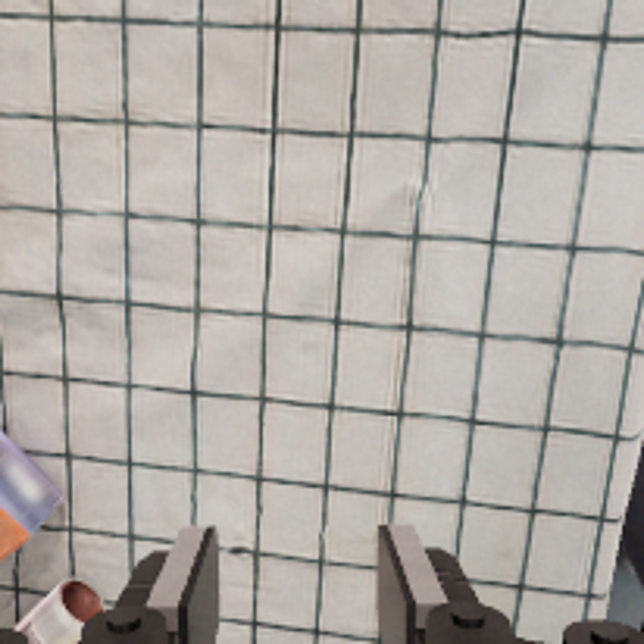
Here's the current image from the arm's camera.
### How much more distant from the viewpoint is the spot at pixel column 479, row 589 than the spot at pixel column 520, row 35?
A: 6.0 cm B: 1.3 cm C: 0.6 cm D: 2.8 cm
A: 6.0 cm

### Check which of the spot at pixel column 476, row 633 and the spot at pixel column 254, row 82 is farther from the camera.
A: the spot at pixel column 476, row 633 B: the spot at pixel column 254, row 82
B: the spot at pixel column 254, row 82

### Next, the distance between the spot at pixel column 479, row 589 and the spot at pixel column 426, row 461.
A: 8.3 cm B: 17.6 cm
A: 8.3 cm

### i need the depth for the spot at pixel column 1, row 554
A: 41.0 cm B: 20.2 cm
A: 41.0 cm

### Estimate depth: the spot at pixel column 426, row 461.
A: 76.1 cm B: 42.3 cm
B: 42.3 cm

### Could you estimate how far the spot at pixel column 586, row 529 is from the camera?
A: 41.9 cm B: 64.3 cm C: 27.4 cm D: 17.9 cm
A: 41.9 cm

### Distance from the spot at pixel column 586, row 529 to the spot at pixel column 1, row 554?
A: 62.5 cm B: 31.7 cm
B: 31.7 cm

